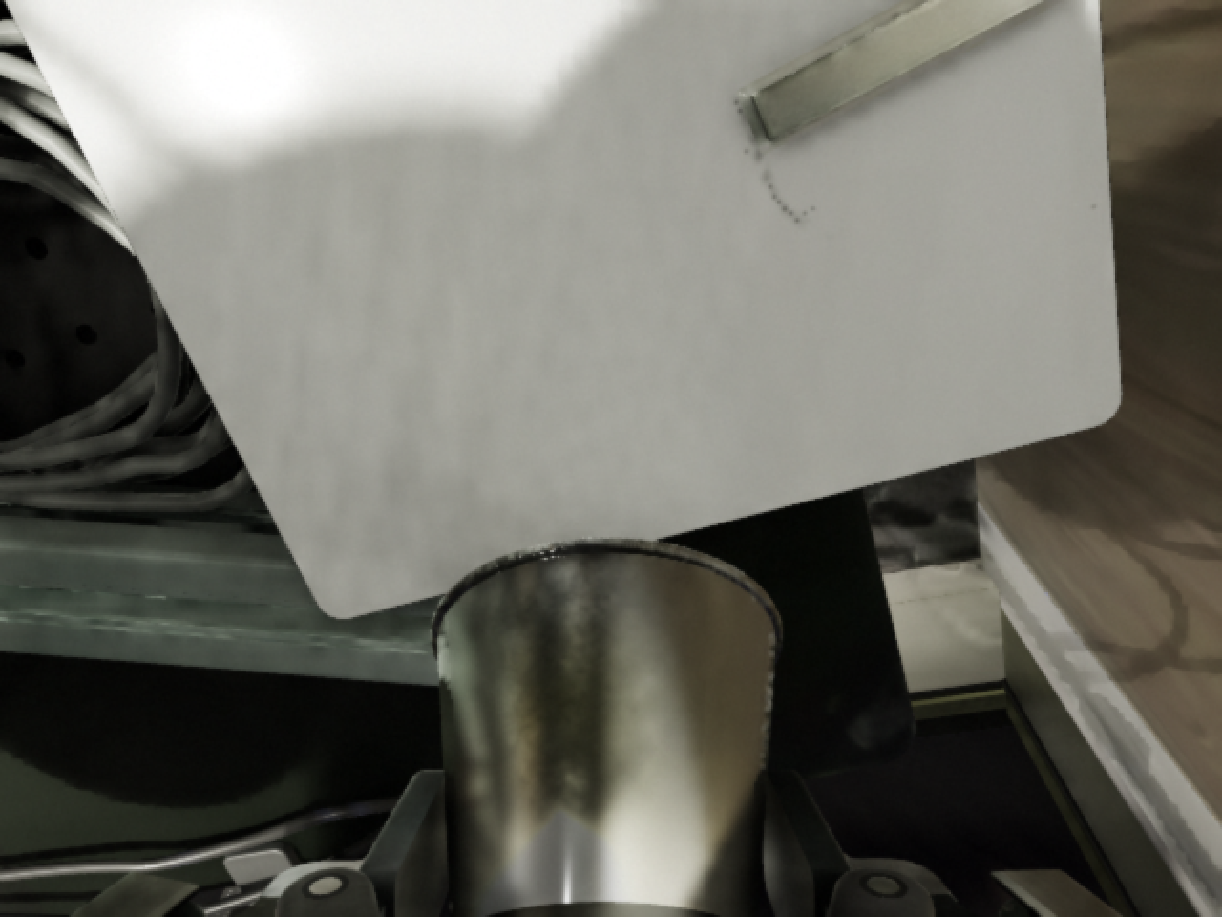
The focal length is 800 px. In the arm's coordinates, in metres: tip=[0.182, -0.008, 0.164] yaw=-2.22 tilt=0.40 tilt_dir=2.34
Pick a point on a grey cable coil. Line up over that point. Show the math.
Grey cable coil: pixel (142, 453)
Spot straight below the gripper: (631, 523)
Error right in the picture ~ -0.137 m
Error up in the picture ~ 0.032 m
Picture right, in the arm's axes = (cos(yaw), sin(yaw)) = (cos(-2.22), sin(-2.22)) = (-0.605, -0.797)
Picture up, in the arm's axes = (-sin(yaw), cos(yaw)) = (0.797, -0.605)
Move = error right * picture right + error up * picture up = -0.137 * (-0.605, -0.797) + 0.032 * (0.797, -0.605) = (0.108, 0.090) m
Goal = tip + move = (0.182, -0.008) + (0.108, 0.090) = (0.290, 0.082) m
Distance to move = sqrt(0.108**2 + 0.090**2) = 0.141 m
Lined up before the move (within 0.02 m)? 0.141 >= 0.02, so no
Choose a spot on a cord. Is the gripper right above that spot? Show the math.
Cord: pixel (6, 872)
Spot straight below the gripper: (631, 523)
Error right in the picture ~ -0.252 m
Error up in the picture ~ -0.165 m
Picture right, in the arm's axes = (cos(yaw), sin(yaw)) = (cos(-2.22), sin(-2.22)) = (-0.605, -0.797)
Picture up, in the arm's axes = (-sin(yaw), cos(yaw)) = (0.797, -0.605)
Move = error right * picture right + error up * picture up = -0.252 * (-0.605, -0.797) + (-0.165) * (0.797, -0.605) = (0.021, 0.301) m
Goal = tip + move = (0.182, -0.008) + (0.021, 0.301) = (0.203, 0.293) m
Distance to move = sqrt(0.021**2 + 0.301**2) = 0.302 m
Lined up (within 0.02 m)? 0.302 >= 0.02, so no
